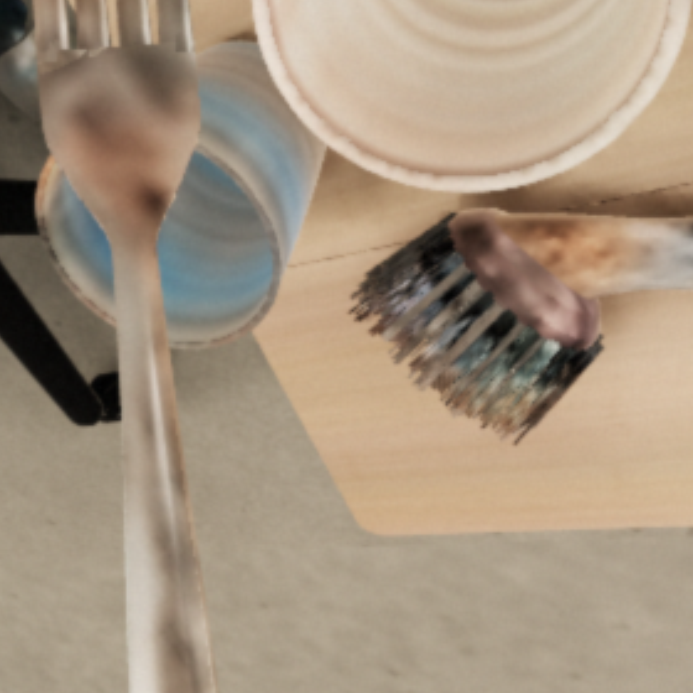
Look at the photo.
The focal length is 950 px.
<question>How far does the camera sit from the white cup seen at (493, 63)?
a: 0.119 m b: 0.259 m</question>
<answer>b</answer>
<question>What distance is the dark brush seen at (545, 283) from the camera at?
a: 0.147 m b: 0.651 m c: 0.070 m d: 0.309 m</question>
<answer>d</answer>
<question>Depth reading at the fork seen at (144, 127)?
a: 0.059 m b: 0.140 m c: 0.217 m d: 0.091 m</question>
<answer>b</answer>
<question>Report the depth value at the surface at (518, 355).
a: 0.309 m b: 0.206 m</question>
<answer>a</answer>
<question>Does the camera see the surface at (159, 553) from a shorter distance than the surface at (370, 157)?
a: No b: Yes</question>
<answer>b</answer>
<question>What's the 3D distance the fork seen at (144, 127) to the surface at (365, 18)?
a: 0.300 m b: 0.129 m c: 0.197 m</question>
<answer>b</answer>
